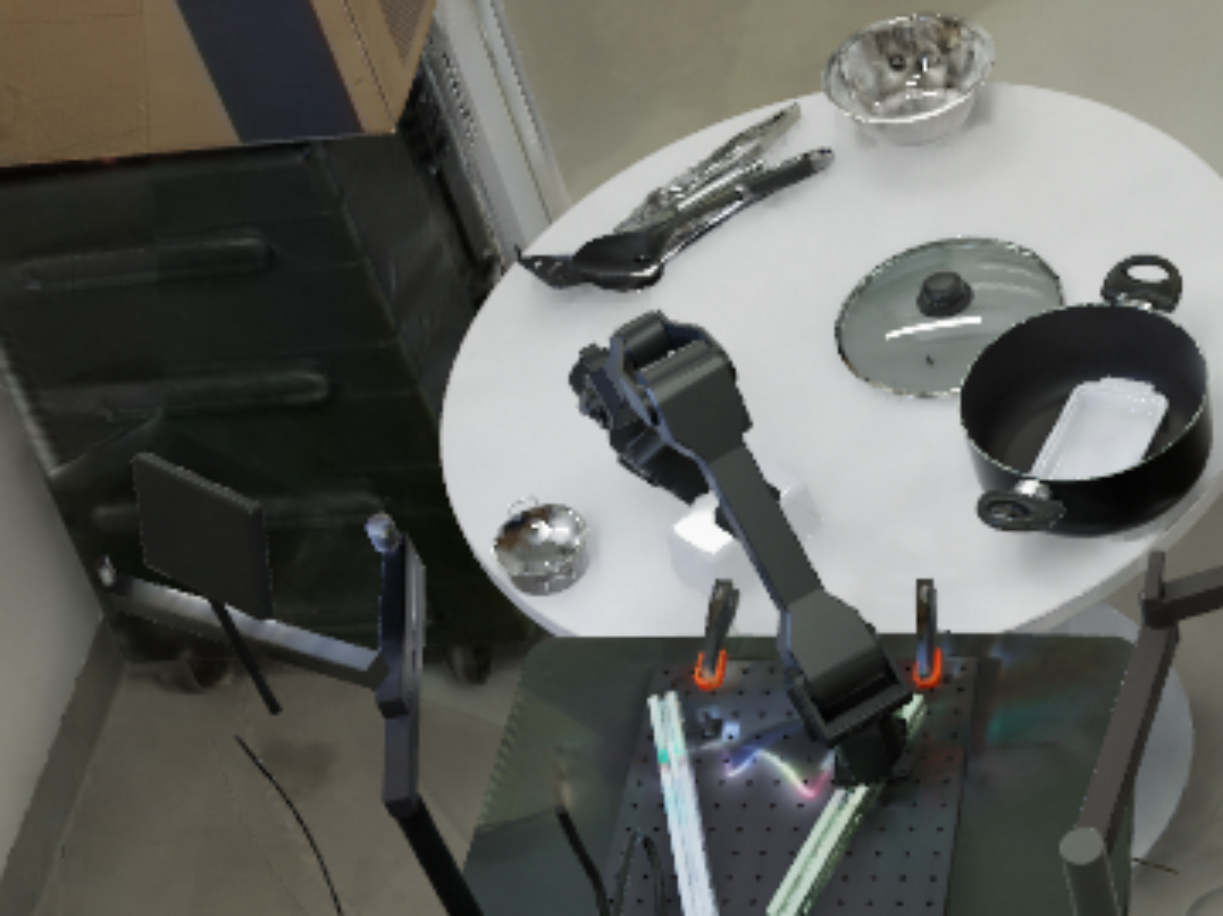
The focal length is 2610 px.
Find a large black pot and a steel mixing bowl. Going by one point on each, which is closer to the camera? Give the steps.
Large black pot: at (1016, 396), depth ≈ 266.4 cm
Steel mixing bowl: at (921, 66), depth ≈ 306.3 cm
Depths: 266.4 < 306.3
Closer: large black pot
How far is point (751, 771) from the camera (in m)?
2.308
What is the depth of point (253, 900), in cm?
344.2
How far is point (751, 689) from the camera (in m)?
2.371
